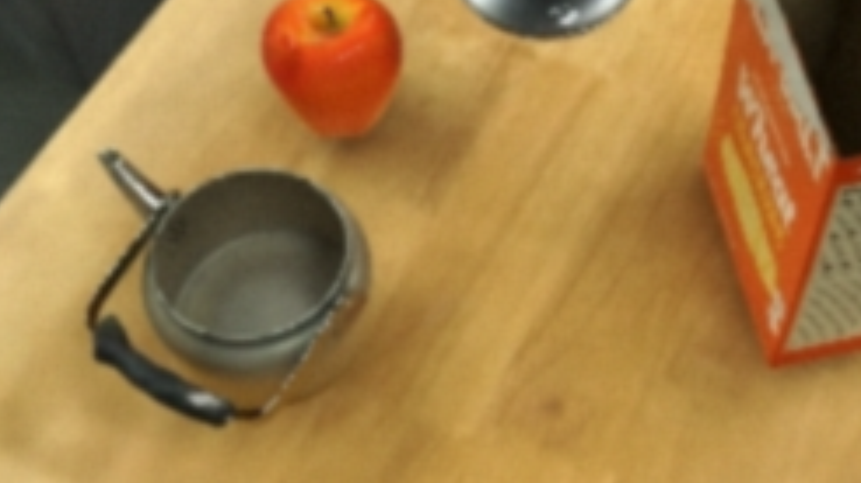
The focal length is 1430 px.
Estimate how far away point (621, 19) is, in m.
0.89
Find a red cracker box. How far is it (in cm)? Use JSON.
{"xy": [817, 71], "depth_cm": 77.7}
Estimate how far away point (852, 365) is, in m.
0.77
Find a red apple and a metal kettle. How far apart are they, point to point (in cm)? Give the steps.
Red apple: at (358, 50), depth ≈ 76.6 cm
Metal kettle: at (257, 281), depth ≈ 77.6 cm
Offset in the image plane ≈ 13.6 cm
Depth offset = 77.6 - 76.6 = 1.0 cm
Distance = √(offset in the image plane² + depth offset²) = √(13.6² + 1.0²) = 13.6 cm
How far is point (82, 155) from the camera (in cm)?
81.6
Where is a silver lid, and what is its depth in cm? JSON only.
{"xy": [551, 12], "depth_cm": 70.6}
